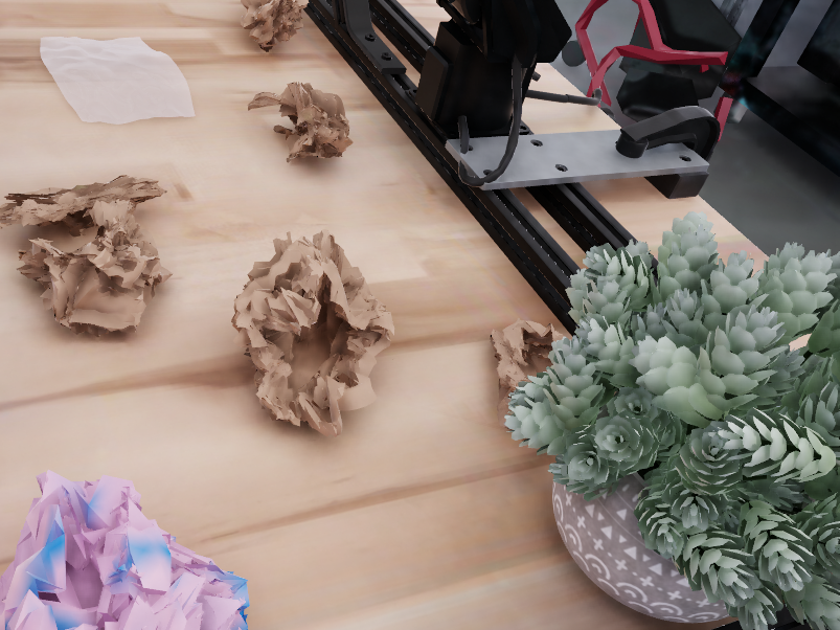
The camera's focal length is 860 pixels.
distance from the translucent sheet at (128, 91) to the green plant at (682, 428)?
About 15.8 inches
What would you say the width of the brown crumpled paper ball at (313, 362) is?
About 2.7 inches
Pick the farther one: the flat brown crumpled paper at (37, 209) or the translucent sheet at (128, 91).
The translucent sheet
